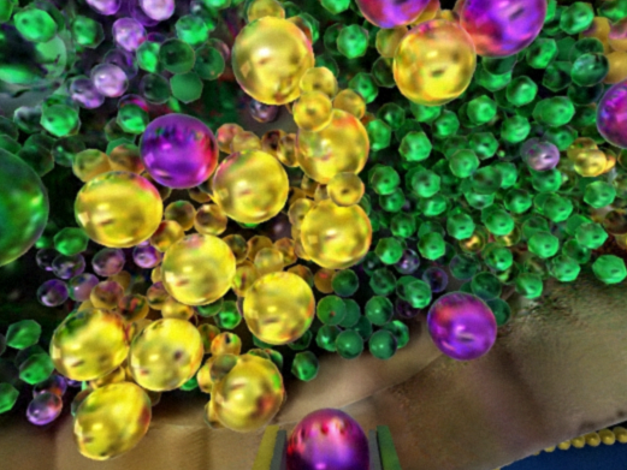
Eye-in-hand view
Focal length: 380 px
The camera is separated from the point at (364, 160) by 0.142m.
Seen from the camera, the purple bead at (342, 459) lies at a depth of 0.123m.
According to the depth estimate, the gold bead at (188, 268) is 0.147m from the camera.
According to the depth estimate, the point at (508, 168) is 0.179m from the camera.
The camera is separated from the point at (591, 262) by 0.200m.
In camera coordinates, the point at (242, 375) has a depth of 0.154m.
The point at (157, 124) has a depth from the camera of 0.141m.
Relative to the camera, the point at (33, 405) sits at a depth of 0.189m.
